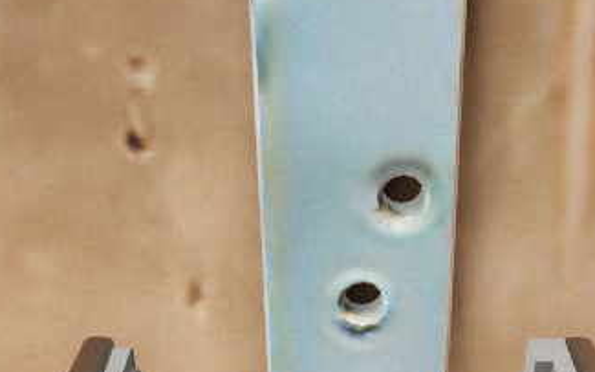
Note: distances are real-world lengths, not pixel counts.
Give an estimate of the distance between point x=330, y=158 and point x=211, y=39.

Approx. 0.8 in

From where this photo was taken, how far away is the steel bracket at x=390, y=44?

Approx. 4.3 in

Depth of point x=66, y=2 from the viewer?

Approx. 4.5 in

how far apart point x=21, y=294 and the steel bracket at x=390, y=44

Approx. 2.6 in

